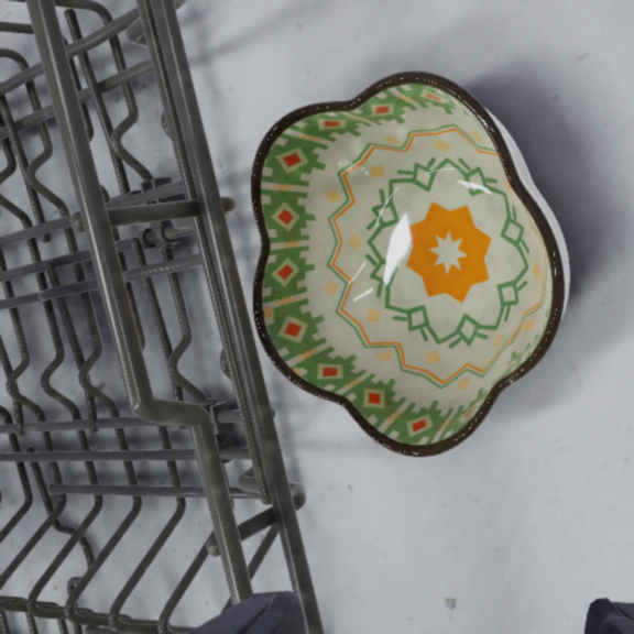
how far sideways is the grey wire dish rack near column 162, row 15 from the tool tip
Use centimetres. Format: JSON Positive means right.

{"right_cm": -6.7}

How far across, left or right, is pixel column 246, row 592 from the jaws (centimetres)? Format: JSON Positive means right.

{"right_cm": -4.7}

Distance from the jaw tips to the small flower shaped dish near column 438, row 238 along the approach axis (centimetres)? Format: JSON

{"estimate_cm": 15.9}

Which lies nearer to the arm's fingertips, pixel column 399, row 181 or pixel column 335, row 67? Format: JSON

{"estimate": "pixel column 399, row 181"}

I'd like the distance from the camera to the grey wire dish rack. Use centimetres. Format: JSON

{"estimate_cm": 20.7}

